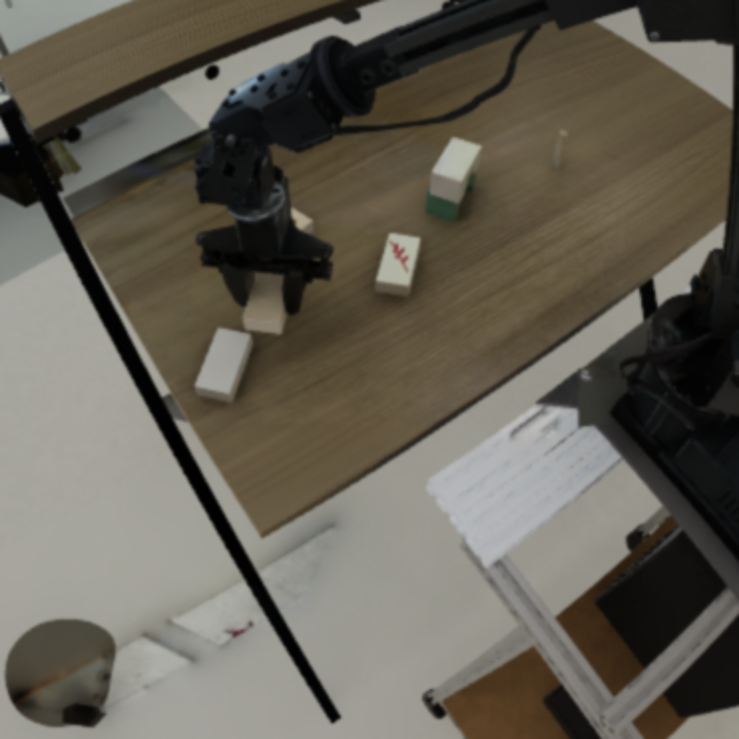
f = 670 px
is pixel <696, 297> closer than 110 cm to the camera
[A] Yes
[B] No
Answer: A
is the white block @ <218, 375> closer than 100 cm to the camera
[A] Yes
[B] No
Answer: A
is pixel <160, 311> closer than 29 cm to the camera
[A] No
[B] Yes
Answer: A
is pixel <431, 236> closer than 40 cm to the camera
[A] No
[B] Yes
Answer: A
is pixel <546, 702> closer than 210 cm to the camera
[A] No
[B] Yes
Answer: B
